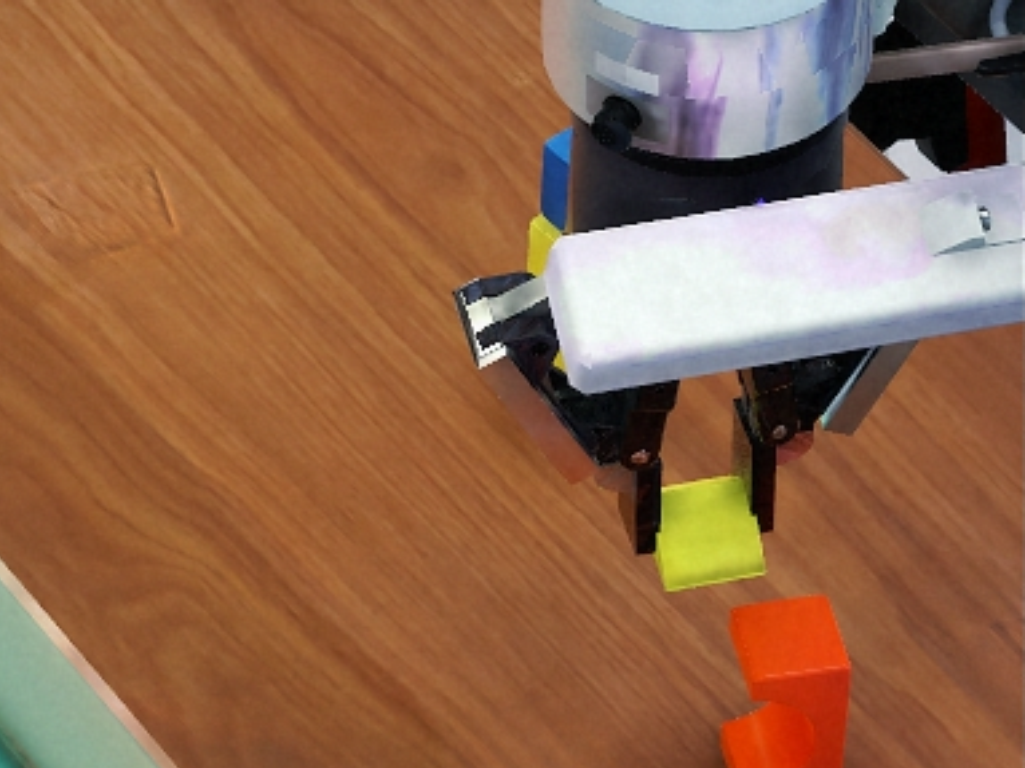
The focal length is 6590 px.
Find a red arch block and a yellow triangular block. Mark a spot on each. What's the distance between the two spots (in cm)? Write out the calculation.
Red arch block: pixel (801, 662), depth ≈ 187.3 cm
Yellow triangular block: pixel (694, 520), depth ≈ 187.4 cm
Offset in the image plane ≈ 5.0 cm
Depth offset = 187.4 - 187.3 = 0.1 cm
Straight-line distance = √(offset in the image plane² + depth offset²) = √(5.0² + 0.1²) = 5.0 cm
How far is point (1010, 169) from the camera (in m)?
1.713
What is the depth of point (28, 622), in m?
1.770
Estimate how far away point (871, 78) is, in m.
1.768
